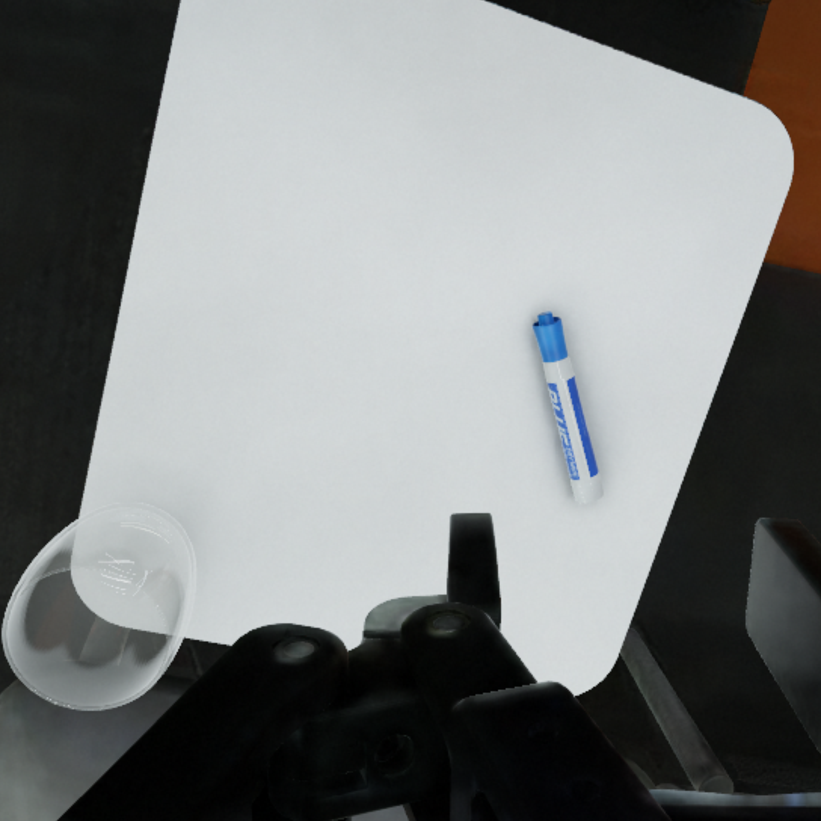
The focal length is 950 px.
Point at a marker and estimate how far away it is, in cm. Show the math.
Position in the image: (580, 453)
Endpoints: (556, 362), (591, 502)
Apparent size = sqrt((591 - 556)^2 + (502 - 362)^2) = 144 px
Real size ≈ 9.2 cm
Distance = focal length * real size / apparent size = 950 * 9.2 / 144 = 60.7 cm
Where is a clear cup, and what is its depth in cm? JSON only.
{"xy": [129, 619], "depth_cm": 56.3}
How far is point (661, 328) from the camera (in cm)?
57.6
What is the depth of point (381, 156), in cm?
53.1
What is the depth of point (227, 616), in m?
0.601
